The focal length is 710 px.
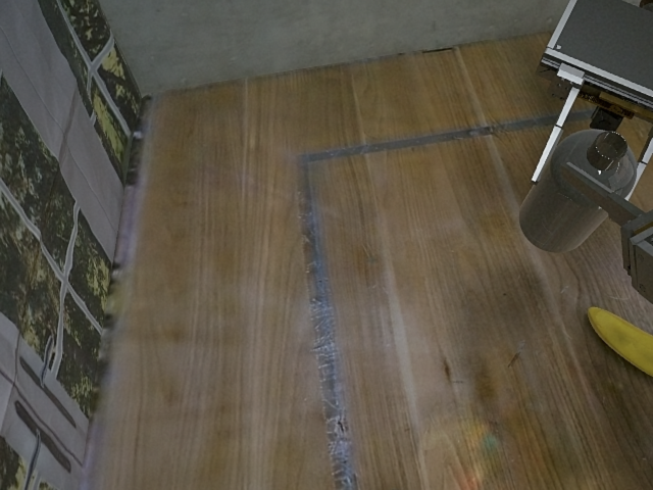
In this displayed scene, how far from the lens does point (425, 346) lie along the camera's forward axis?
782 millimetres

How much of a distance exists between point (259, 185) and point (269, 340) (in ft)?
0.879

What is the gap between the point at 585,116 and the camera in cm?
100.9

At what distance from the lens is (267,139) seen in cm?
106.5

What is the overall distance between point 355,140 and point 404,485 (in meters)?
0.526

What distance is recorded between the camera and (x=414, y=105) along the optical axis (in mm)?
1076

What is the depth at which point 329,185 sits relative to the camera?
38.56 inches

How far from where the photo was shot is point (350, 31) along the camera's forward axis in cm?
114.3

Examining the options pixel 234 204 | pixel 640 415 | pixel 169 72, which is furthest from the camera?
pixel 169 72

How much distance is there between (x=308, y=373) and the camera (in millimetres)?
778

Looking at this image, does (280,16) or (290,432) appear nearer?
(290,432)

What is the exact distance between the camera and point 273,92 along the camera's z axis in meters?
1.145

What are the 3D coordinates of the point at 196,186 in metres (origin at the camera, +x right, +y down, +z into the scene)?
(-0.186, -0.084, 1.013)

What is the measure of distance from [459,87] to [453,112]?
0.210ft

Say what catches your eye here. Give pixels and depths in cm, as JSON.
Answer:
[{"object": "yellow banana", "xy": [609, 326], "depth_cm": 73.9}]

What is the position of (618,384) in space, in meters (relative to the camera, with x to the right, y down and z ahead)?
(0.298, 0.142, 0.723)

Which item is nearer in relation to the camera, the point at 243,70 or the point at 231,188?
the point at 231,188

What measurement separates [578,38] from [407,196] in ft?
1.151
